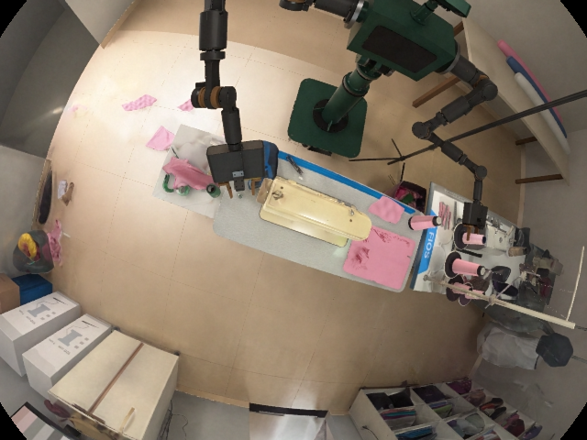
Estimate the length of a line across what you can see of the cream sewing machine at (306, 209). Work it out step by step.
Physical size ≈ 37.7 cm
Opposite edges: (258, 193), (369, 232)
Apparent size = √((369 − 258)² + (232 − 193)²) = 118 px
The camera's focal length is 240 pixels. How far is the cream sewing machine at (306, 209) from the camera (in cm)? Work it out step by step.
Depth = focal length × physical size ÷ apparent size = 240 × 37.7 ÷ 118 = 76.7 cm
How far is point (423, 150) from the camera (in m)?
1.23
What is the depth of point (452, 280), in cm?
90.1
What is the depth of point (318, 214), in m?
0.72
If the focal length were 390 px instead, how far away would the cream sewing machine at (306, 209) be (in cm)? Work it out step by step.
Depth = focal length × physical size ÷ apparent size = 390 × 37.7 ÷ 118 = 124.6 cm
